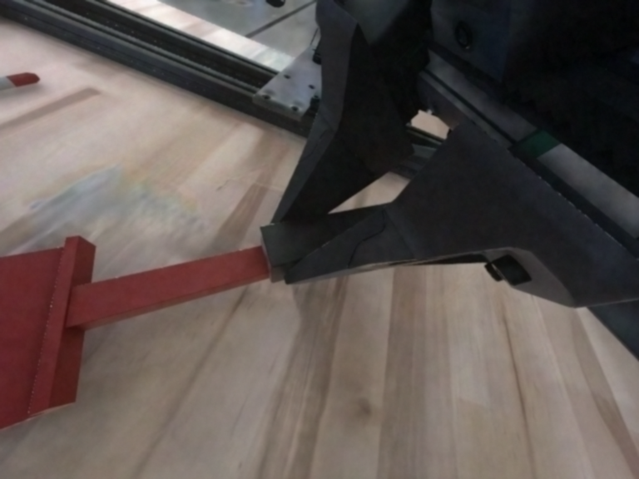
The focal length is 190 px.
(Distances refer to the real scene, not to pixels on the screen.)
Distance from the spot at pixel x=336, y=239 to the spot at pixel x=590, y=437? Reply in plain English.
The segment joining the spot at pixel x=590, y=437 and the spot at pixel x=336, y=239 has a length of 22.0 cm.
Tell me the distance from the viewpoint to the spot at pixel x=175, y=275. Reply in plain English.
The distance from the camera to the spot at pixel x=175, y=275 comes out to 7.6 cm.
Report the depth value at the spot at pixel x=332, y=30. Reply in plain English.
From the lens, the spot at pixel x=332, y=30 is about 5.1 cm away.
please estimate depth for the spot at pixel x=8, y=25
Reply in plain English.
The distance from the camera to the spot at pixel x=8, y=25 is 19.4 cm.
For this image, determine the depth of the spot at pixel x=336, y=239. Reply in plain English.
The spot at pixel x=336, y=239 has a depth from the camera of 6.1 cm.
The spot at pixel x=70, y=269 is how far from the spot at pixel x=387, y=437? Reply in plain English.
A string stretched from the spot at pixel x=387, y=437 to the spot at pixel x=70, y=269 would measure 15.8 cm.
